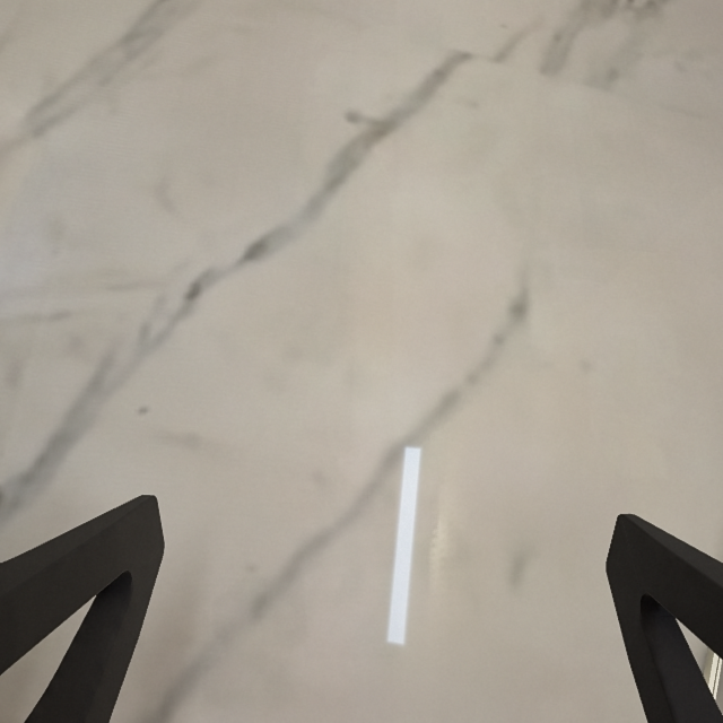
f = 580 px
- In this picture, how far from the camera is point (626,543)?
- approximately 10.6 cm
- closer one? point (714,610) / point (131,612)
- point (714,610)
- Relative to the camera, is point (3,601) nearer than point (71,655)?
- yes
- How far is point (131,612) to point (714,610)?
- approximately 9.3 cm
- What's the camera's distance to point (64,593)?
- approximately 8.2 cm
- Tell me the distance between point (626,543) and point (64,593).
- approximately 9.4 cm
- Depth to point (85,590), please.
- approximately 8.7 cm
